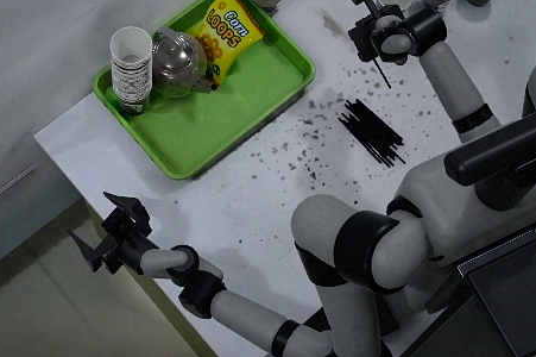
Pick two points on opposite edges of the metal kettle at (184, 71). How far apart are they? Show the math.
Real size ≈ 11.7 cm
Edges: (184, 33), (184, 95)
Apparent size = 95 - 33 = 62 px
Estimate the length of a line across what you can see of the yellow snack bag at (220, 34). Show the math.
Real size ≈ 10.2 cm
Edges: (203, 19), (241, 53)
Apparent size = sqrt((241 - 203)^2 + (53 - 19)^2) = 51 px
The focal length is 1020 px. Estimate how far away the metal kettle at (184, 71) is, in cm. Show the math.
Distance = focal length * real size / apparent size = 1020 * 11.7 / 62 = 192.5 cm
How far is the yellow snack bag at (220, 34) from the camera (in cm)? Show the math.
Distance = focal length * real size / apparent size = 1020 * 10.2 / 51 = 204.0 cm
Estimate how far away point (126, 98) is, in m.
1.86
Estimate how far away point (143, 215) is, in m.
1.70
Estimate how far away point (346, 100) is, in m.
1.97
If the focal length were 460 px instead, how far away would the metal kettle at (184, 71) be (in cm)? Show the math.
Distance = focal length * real size / apparent size = 460 * 11.7 / 62 = 86.8 cm
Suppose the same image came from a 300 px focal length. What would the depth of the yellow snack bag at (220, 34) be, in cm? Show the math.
Distance = focal length * real size / apparent size = 300 * 10.2 / 51 = 60.0 cm
